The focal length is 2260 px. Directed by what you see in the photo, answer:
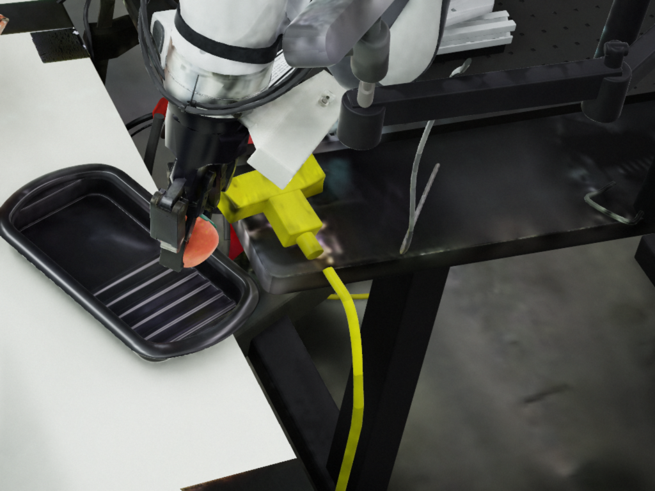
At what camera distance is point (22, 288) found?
2081mm

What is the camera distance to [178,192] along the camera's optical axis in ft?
6.22

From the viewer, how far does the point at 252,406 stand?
202.5 cm

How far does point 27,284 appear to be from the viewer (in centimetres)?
208.6

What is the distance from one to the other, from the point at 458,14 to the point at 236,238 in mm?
335

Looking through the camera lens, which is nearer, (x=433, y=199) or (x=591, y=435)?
(x=433, y=199)

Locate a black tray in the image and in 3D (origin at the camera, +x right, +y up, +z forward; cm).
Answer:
(82, 226), at (-23.3, 1.9, 215.1)

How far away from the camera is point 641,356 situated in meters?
3.27

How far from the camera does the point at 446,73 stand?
2.32 m

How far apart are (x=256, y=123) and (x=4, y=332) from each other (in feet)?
1.13

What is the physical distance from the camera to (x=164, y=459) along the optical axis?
1961mm

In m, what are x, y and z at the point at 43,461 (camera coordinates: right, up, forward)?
(-0.244, -0.185, 1.936)

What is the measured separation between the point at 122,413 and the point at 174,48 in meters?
0.35

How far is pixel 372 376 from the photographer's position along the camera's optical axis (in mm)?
2772

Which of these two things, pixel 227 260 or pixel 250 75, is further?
pixel 227 260

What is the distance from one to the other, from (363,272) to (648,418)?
1.16m

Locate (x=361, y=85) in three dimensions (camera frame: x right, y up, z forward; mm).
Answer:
(24, 114, 1611)

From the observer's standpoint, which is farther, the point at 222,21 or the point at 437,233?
the point at 437,233
